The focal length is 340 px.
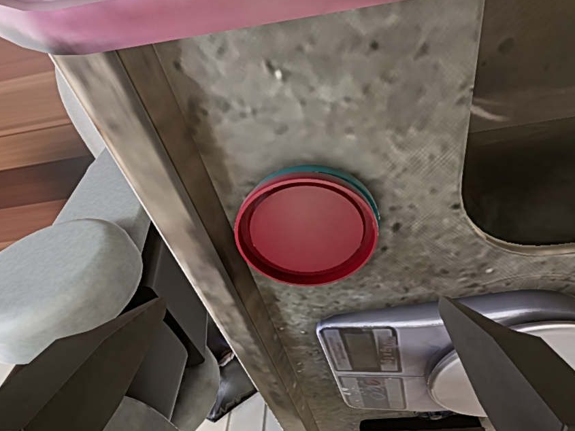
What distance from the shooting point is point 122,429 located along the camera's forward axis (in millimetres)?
246

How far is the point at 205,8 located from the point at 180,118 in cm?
8.7

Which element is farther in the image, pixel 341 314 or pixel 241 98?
pixel 341 314

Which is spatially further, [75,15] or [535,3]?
[535,3]

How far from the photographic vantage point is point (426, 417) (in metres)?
0.360

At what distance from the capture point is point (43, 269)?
0.294 m

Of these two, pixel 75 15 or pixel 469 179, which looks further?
pixel 469 179

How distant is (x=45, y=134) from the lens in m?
1.195

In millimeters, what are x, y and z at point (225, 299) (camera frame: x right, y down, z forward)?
(-42, 58, 233)

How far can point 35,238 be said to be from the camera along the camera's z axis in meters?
0.339

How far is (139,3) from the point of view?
8.8 centimetres

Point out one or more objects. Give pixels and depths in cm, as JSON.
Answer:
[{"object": "red lid", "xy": [286, 246], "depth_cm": 20.4}]

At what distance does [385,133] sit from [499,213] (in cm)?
16.5

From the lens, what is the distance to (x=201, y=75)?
159 millimetres

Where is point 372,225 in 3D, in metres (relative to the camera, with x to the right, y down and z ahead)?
(0.049, 0.006, 0.192)

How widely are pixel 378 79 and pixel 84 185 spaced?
18.30 inches

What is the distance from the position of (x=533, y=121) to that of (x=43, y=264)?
483mm

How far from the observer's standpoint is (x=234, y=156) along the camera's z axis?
7.20 inches
